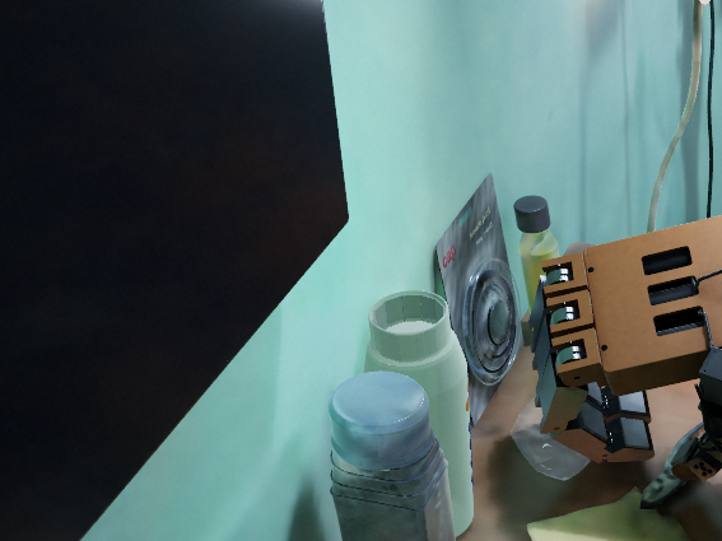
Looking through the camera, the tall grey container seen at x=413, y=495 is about 42.8 inches away.
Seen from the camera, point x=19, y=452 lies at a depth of 28.9 inches.
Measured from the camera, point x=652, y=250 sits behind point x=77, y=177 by 18.8 inches.
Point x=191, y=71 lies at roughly 32.3 inches from the camera.
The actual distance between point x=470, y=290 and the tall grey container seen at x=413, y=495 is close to 11.6 inches.
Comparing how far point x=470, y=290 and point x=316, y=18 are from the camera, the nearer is point x=316, y=18.
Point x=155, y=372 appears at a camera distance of 32.8 inches.
